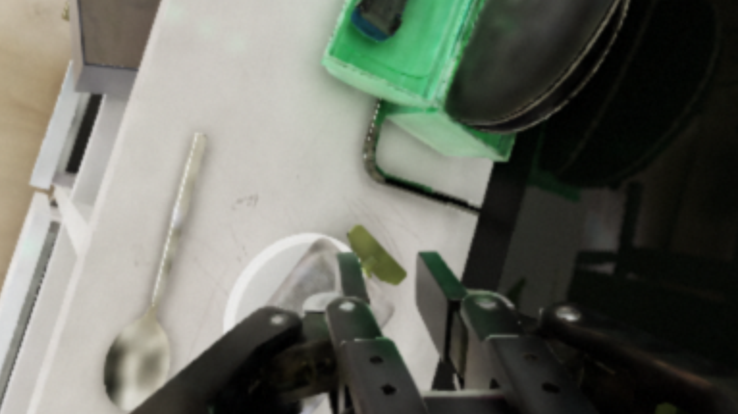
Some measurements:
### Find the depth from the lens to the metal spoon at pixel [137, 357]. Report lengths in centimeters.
24.8 centimetres.

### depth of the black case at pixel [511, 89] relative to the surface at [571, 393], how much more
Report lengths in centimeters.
19.3 centimetres.

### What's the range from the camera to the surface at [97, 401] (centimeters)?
23.9 centimetres.

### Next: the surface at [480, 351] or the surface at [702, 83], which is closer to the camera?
The surface at [480, 351].

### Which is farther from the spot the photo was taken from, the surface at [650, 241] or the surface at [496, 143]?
The surface at [496, 143].

